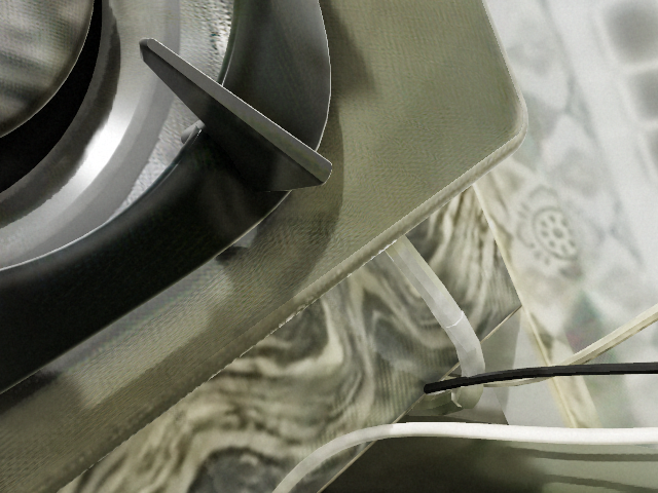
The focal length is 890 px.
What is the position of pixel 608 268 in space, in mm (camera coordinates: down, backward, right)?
(13, -521, 162)

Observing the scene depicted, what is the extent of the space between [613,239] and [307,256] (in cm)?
28.1

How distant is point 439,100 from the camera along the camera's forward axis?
0.321 m

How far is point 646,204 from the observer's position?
18.91 inches

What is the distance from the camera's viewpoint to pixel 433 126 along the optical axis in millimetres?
318

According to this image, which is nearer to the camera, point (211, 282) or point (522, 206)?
point (211, 282)

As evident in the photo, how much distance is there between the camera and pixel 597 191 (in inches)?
19.61

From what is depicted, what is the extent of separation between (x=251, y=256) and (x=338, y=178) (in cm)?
4.3

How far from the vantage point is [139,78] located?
0.255 metres

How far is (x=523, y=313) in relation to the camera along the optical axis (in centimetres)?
59.1

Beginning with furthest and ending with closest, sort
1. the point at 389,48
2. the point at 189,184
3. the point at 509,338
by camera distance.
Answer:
the point at 509,338 → the point at 389,48 → the point at 189,184

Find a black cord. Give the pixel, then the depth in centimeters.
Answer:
(618,370), 44.0 centimeters

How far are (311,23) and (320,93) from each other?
0.068ft

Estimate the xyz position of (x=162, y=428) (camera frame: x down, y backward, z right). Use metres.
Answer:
(0.088, -0.427, -0.080)

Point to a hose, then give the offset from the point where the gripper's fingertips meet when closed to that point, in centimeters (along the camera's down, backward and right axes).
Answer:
(407, 259), offset (-0.2, -27.4, 12.4)

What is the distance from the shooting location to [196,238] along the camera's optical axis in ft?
0.768

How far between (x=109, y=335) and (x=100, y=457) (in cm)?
3.3

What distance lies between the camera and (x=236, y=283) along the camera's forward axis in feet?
0.873

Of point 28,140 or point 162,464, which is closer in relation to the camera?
point 28,140

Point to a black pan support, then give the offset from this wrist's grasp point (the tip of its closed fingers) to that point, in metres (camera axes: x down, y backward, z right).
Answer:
(271,61), offset (-0.059, -0.052, 0.068)

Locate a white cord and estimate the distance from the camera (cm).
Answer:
(313, 458), 40.2 cm
